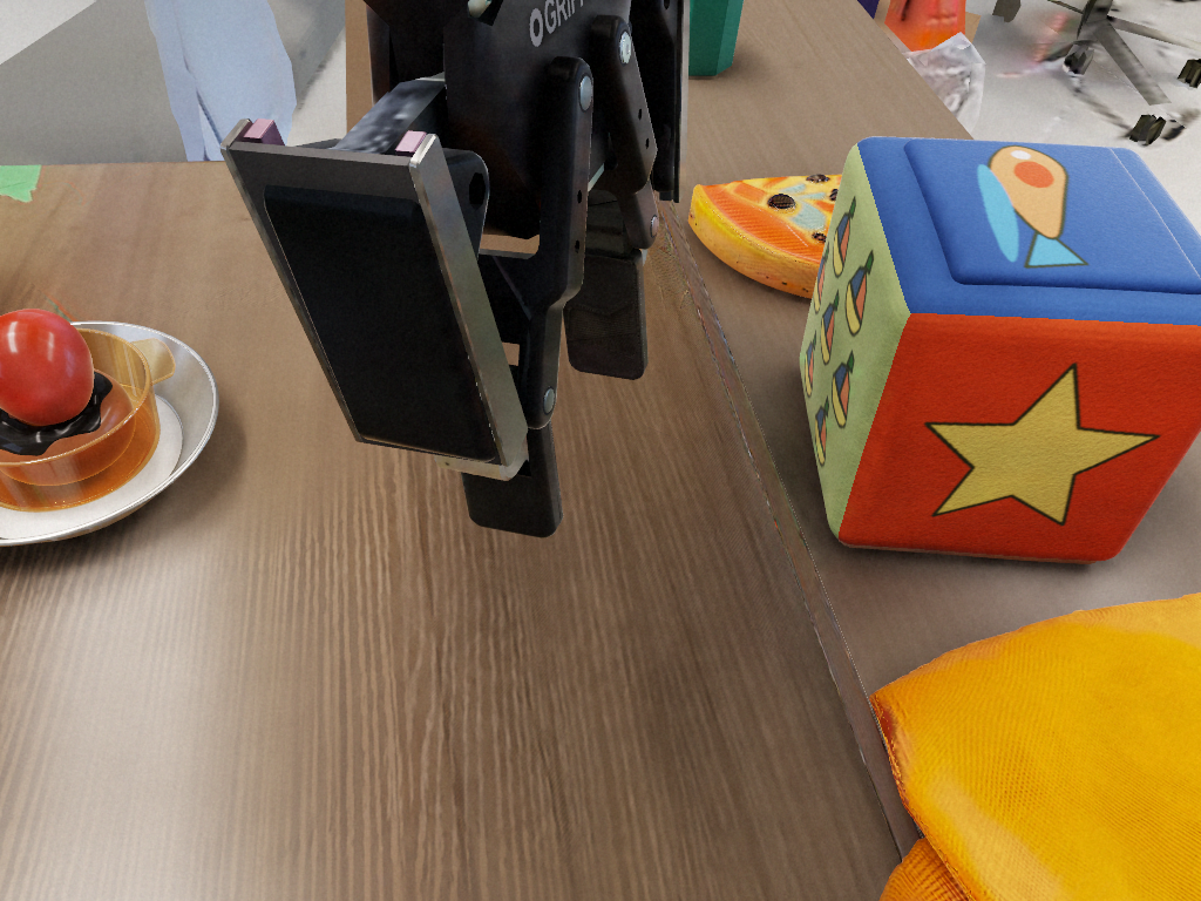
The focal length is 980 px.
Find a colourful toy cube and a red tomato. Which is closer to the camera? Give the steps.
Colourful toy cube: at (968, 413), depth ~ 22.2 cm
Red tomato: at (29, 379), depth ~ 38.5 cm
Comparison: 22.2 < 38.5
Closer: colourful toy cube
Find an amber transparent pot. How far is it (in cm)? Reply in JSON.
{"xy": [110, 465], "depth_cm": 40.7}
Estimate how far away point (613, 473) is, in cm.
45.5
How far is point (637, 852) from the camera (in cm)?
33.2
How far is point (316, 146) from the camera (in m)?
0.150
